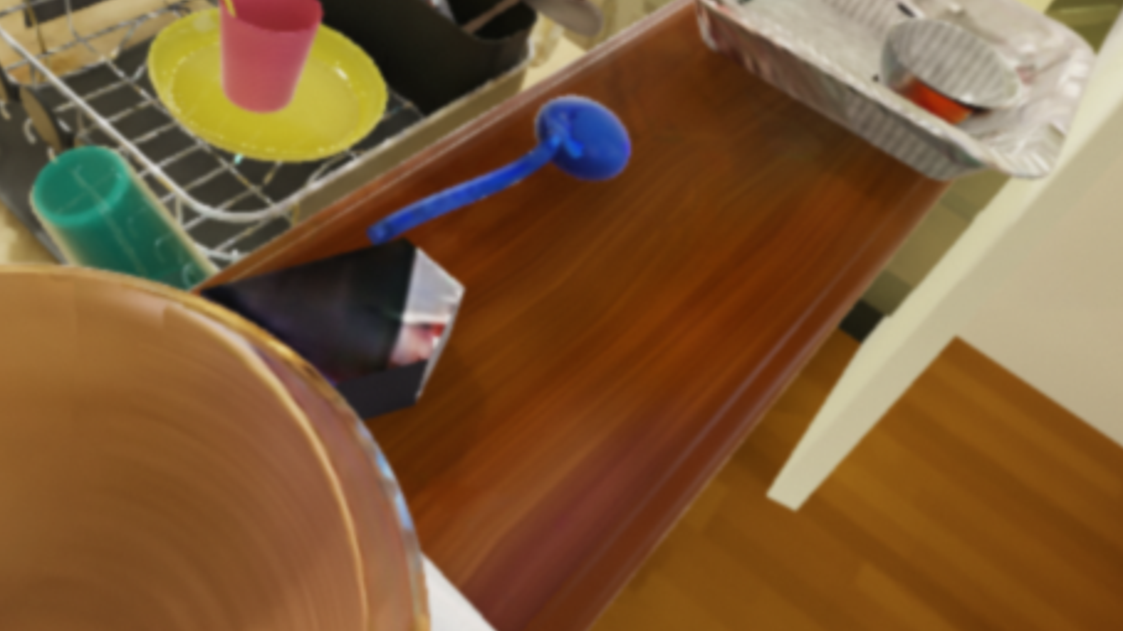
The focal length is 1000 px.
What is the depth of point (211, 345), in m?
0.40
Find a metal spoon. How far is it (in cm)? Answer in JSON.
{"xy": [584, 11], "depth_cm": 78.6}
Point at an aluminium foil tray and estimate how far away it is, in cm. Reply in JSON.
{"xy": [782, 3], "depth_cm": 93.1}
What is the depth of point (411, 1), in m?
0.81
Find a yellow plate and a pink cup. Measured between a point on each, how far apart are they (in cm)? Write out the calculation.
Yellow plate: at (342, 115), depth ~ 81.4 cm
Pink cup: at (263, 80), depth ~ 75.1 cm
Offset in the image plane ~ 5.3 cm
Depth offset = 81.4 - 75.1 = 6.3 cm
Total distance = sqrt(offset in the image plane**2 + depth offset**2) = sqrt(5.3**2 + 6.3**2) = 8.2 cm
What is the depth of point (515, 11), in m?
0.84
